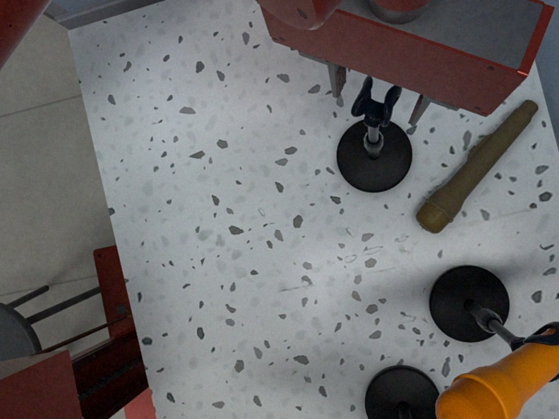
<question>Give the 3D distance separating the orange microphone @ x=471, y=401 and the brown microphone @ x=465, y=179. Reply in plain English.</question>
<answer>391 mm or so.</answer>
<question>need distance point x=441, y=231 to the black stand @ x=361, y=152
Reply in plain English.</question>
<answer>Close to 169 mm.</answer>
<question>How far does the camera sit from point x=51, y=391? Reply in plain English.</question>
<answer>Approximately 468 mm.</answer>
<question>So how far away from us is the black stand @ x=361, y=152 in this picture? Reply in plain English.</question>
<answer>Roughly 715 mm.</answer>
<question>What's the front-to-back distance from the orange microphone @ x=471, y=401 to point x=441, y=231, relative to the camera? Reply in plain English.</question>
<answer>Roughly 368 mm farther from the camera.</answer>
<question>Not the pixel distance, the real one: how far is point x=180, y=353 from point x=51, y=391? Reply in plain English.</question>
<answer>The distance is about 326 mm.</answer>
